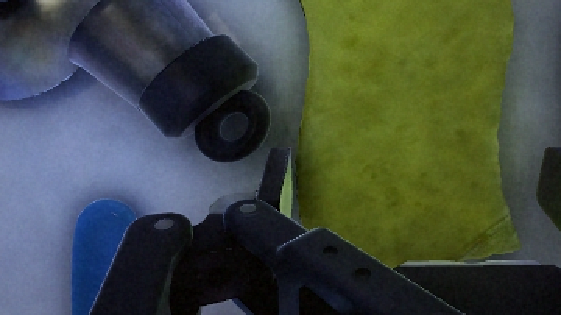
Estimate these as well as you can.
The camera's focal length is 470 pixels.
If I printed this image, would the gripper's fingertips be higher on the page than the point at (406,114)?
no
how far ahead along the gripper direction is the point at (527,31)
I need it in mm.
26 mm
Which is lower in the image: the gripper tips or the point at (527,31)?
the gripper tips
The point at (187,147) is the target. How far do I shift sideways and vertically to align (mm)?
left: 83 mm, then up: 1 mm
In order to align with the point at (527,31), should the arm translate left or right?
right
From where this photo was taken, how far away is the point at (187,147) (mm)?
178 mm
